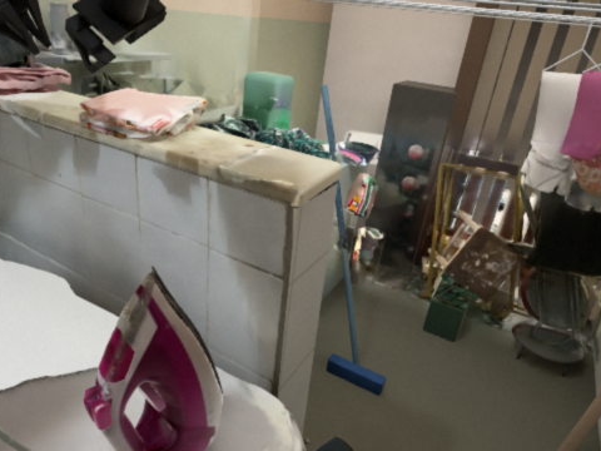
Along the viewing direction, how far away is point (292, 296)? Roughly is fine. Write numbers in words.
seventy-five centimetres
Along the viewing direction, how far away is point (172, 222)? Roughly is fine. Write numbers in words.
eighty-one centimetres
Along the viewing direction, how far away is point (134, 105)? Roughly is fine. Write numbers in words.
eighty-three centimetres
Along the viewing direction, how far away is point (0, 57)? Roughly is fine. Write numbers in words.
one hundred centimetres
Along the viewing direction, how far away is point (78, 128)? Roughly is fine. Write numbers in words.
eighty-five centimetres
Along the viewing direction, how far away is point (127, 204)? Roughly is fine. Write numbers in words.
eighty-five centimetres
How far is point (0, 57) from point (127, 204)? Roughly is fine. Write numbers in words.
fifty-one centimetres
